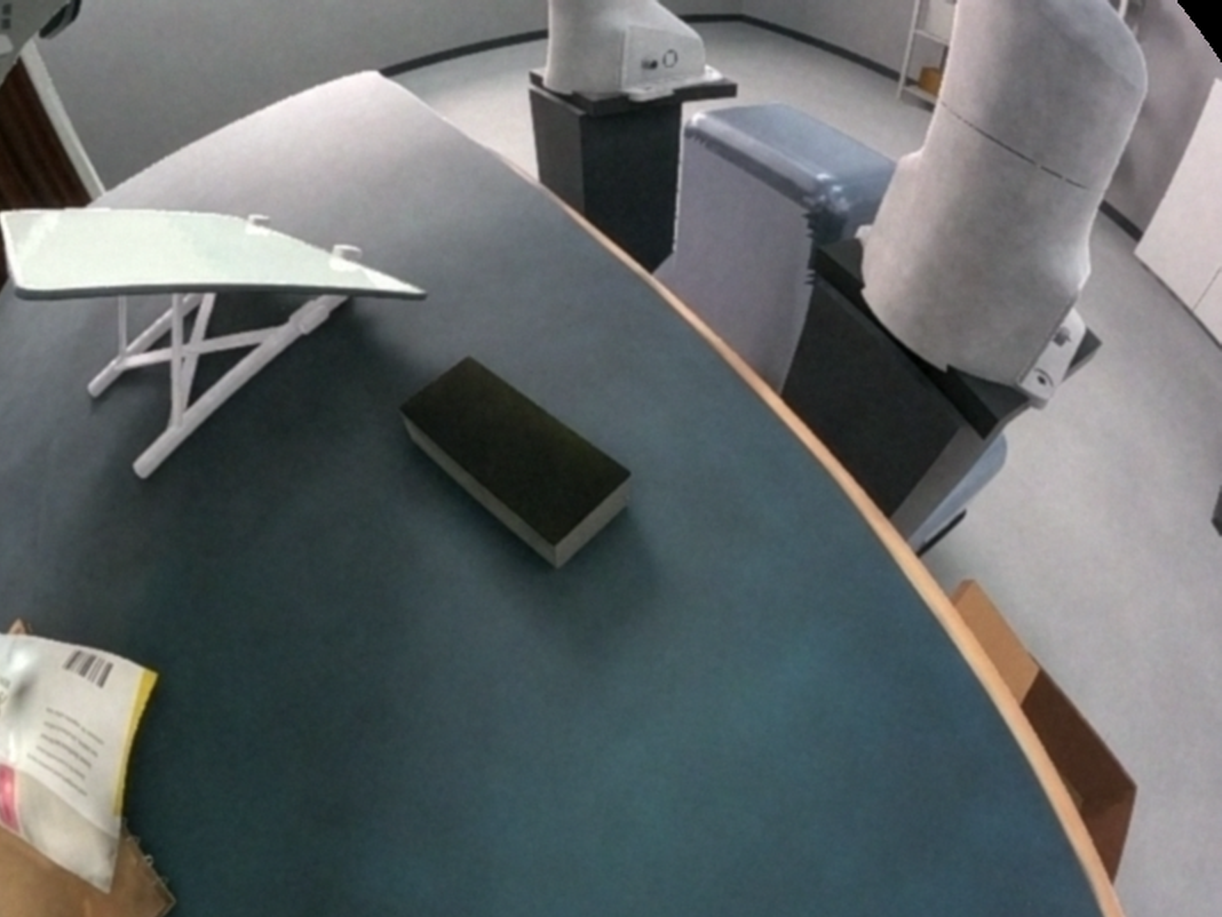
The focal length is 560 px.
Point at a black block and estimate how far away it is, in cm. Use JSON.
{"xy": [524, 486], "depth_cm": 24.1}
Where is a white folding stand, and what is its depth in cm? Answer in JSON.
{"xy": [279, 342], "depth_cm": 33.7}
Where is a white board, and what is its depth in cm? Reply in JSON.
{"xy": [98, 262], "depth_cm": 18.2}
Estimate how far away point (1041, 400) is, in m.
0.246
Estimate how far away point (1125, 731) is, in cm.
69.6
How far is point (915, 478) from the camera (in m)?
0.321
